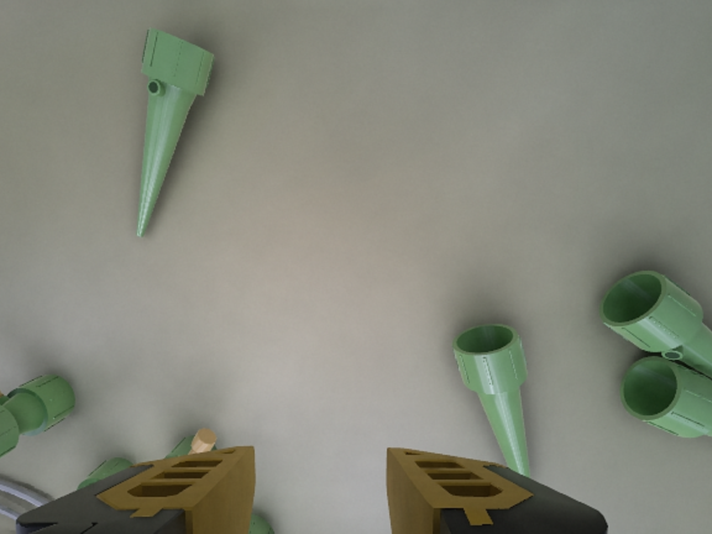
Input: So how far away from us is the point at (689, 351) in this picture in cm? Roughly is fine.
Output: approx. 18 cm
Input: Along the viewing direction, how far away is the loose green spike at (668, 308) in cm? Roughly is fine.
Output: approx. 17 cm
Input: What's the camera's distance to the point at (168, 95) in cm? Roughly is fine.
Output: approx. 18 cm
